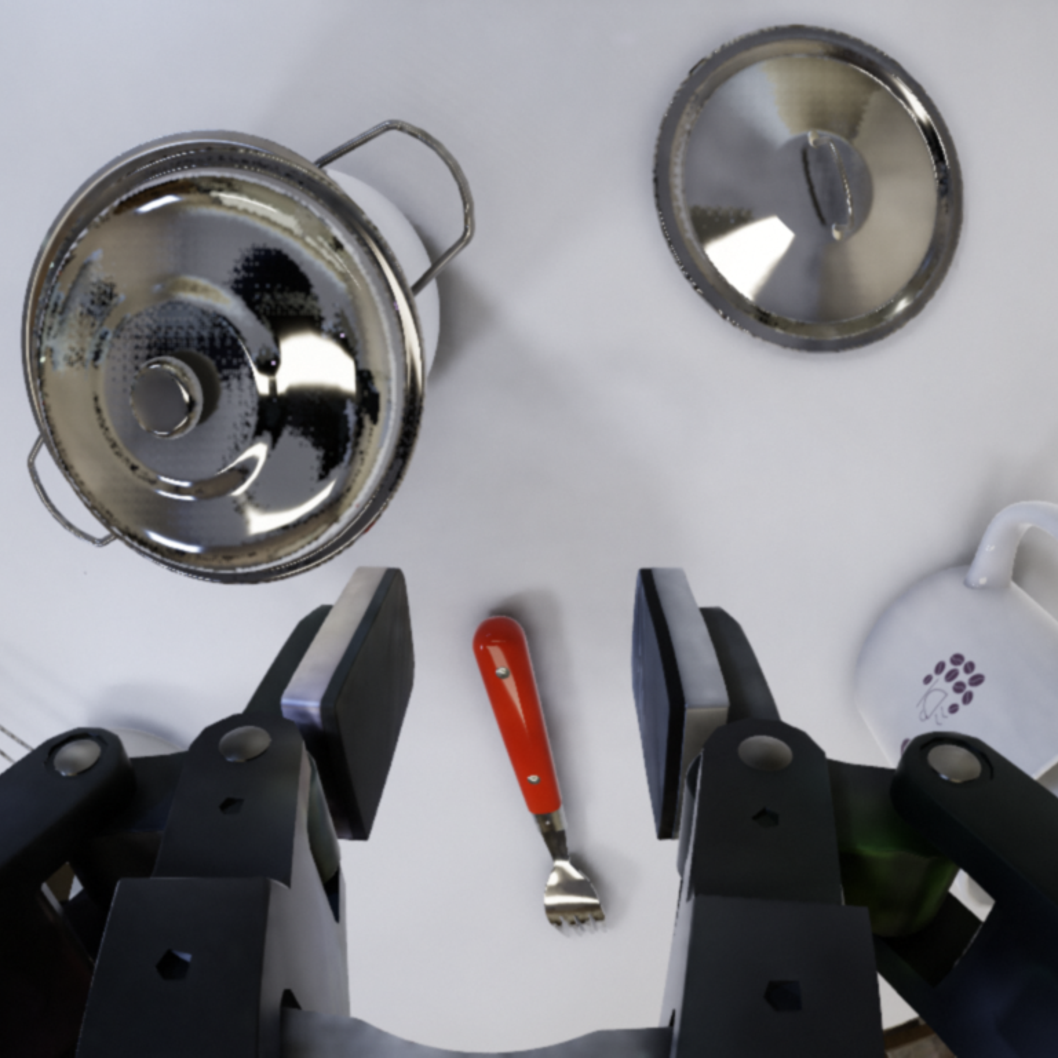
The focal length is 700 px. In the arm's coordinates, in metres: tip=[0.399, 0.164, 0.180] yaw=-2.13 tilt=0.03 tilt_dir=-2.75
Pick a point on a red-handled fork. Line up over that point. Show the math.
Red-handled fork: at (543, 802)
Going straight down, the gripper lands at: (530, 429)
Gap right in the image ≈ 0.002 m
Gap up in the image ≈ -0.140 m
Image right, in the arm's axes = (cos(yaw), sin(yaw)) = (cos(-2.13), sin(-2.13)) = (-0.531, -0.848)
Image up, in the arm's axes = (-sin(yaw), cos(yaw)) = (0.848, -0.531)
Move = gap right * image right + gap up * image up = 0.002 * (-0.531, -0.848) + (-0.140) * (0.848, -0.531) = (-0.120, 0.073) m
Target = tip + move = (0.399, 0.164) + (-0.120, 0.073) = (0.279, 0.237) m
Distance to move = sqrt((-0.120)^2 + 0.073^2) = 0.140 m
Lined up to begin with (within 0.02 m)? 0.140 >= 0.02, so no
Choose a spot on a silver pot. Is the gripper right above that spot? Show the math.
Silver pot: at (58, 230)
Going straight down, the gripper lands at: (530, 429)
Gap right in the image ≈ -0.101 m
Gap up in the image ≈ 0.069 m
Image right, in the arm's axes = (cos(yaw), sin(yaw)) = (cos(-2.13), sin(-2.13)) = (-0.531, -0.848)
Image up, in the arm's axes = (-sin(yaw), cos(yaw)) = (0.848, -0.531)
Move = gap right * image right + gap up * image up = -0.101 * (-0.531, -0.848) + 0.069 * (0.848, -0.531) = (0.112, 0.049) m
Target = tip + move = (0.399, 0.164) + (0.112, 0.049) = (0.511, 0.213) m
Distance to move = sqrt(0.112^2 + 0.049^2) = 0.122 m
Lined up (within 0.02 m)? 0.122 >= 0.02, so no
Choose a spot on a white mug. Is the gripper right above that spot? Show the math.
White mug: at (1050, 701)
Going straight down, the gripper lands at: (530, 429)
Gap right in the image ≈ 0.144 m
Gap up in the image ≈ -0.053 m
Image right, in the arm's axes = (cos(yaw), sin(yaw)) = (cos(-2.13), sin(-2.13)) = (-0.531, -0.848)
Image up, in the arm's axes = (-sin(yaw), cos(yaw)) = (0.848, -0.531)
Move = gap right * image right + gap up * image up = 0.144 * (-0.531, -0.848) + (-0.053) * (0.848, -0.531) = (-0.121, -0.094) m
Target = tip + move = (0.399, 0.164) + (-0.121, -0.094) = (0.278, 0.070) m
Distance to move = sqrt((-0.121)^2 + (-0.094)^2) = 0.153 m
Lined up (within 0.02 m)? 0.153 >= 0.02, so no
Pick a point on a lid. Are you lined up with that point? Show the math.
Lid: at (174, 427)
Going straight down, the gripper lands at: (530, 429)
Gap right in the image ≈ -0.064 m
Gap up in the image ≈ 0.027 m
Image right, in the arm's axes = (cos(yaw), sin(yaw)) = (cos(-2.13), sin(-2.13)) = (-0.531, -0.848)
Image up, in the arm's axes = (-sin(yaw), cos(yaw)) = (0.848, -0.531)
Move = gap right * image right + gap up * image up = -0.064 * (-0.531, -0.848) + 0.027 * (0.848, -0.531) = (0.057, 0.040) m
Target = tip + move = (0.399, 0.164) + (0.057, 0.040) = (0.456, 0.204) m
Distance to move = sqrt(0.057^2 + 0.040^2) = 0.070 m
Lined up (within 0.02 m)? 0.070 >= 0.02, so no
